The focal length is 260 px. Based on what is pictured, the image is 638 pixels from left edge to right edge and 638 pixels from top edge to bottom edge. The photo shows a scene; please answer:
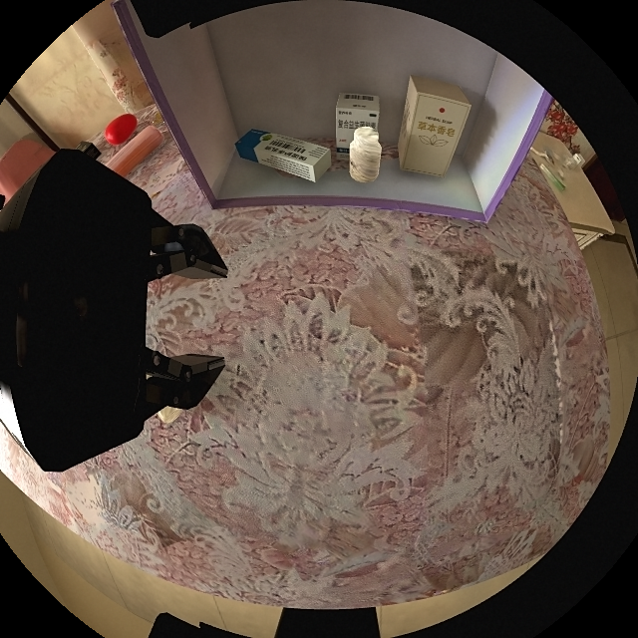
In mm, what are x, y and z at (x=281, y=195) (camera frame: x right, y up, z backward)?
(-39, 128, -253)

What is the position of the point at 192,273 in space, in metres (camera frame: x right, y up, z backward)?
(-0.073, 0.026, -0.140)

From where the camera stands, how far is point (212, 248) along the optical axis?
138mm

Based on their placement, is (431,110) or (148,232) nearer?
(148,232)

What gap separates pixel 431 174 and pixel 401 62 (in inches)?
5.16

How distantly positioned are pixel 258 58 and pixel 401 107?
16.4cm

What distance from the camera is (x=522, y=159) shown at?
144mm

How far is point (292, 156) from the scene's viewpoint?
23.1cm

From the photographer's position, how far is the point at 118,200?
0.056m

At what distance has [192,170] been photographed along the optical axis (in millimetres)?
204

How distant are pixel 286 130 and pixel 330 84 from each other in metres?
0.085

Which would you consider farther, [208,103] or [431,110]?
[208,103]

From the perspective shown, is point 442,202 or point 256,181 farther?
point 256,181

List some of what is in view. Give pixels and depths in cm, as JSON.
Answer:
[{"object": "cream carton", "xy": [442, 105], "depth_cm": 16.0}, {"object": "pink case", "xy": [122, 162], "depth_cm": 27.3}, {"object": "small white bottle", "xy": [363, 171], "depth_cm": 22.4}]

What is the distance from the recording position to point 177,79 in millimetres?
138

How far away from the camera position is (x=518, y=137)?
0.140m

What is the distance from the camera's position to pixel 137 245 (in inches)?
2.64

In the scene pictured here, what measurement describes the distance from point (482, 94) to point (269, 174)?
0.860 ft
